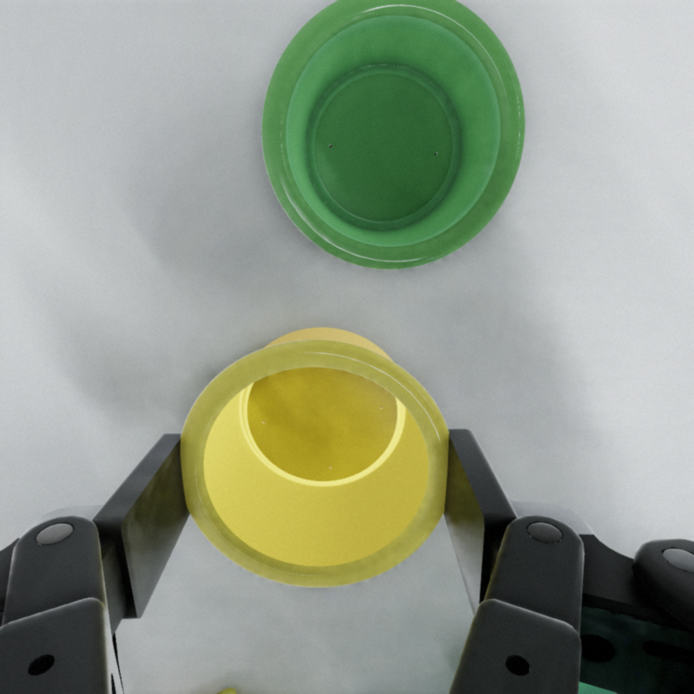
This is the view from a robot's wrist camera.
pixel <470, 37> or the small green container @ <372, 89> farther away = small green container @ <372, 89>
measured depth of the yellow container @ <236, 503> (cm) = 13.5
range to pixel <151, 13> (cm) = 13.1
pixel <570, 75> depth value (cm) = 13.5
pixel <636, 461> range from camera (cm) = 16.8
